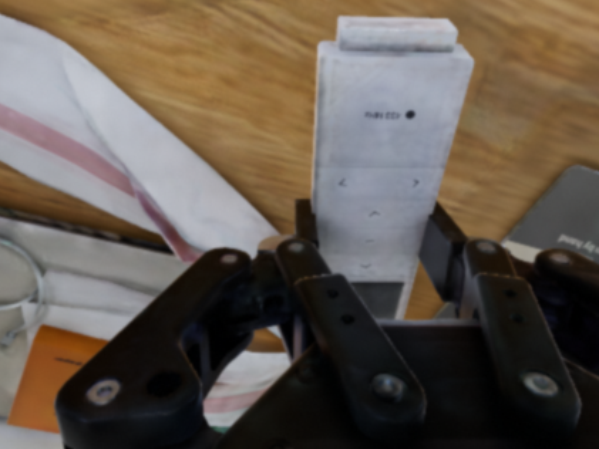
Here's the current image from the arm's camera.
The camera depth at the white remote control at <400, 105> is 12.4 centimetres.
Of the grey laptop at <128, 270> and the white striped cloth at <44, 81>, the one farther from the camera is the grey laptop.
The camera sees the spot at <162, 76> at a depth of 24.0 centimetres.
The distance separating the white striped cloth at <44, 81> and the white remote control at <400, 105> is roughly 20.8 centimetres.
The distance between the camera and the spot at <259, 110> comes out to 25.5 centimetres.
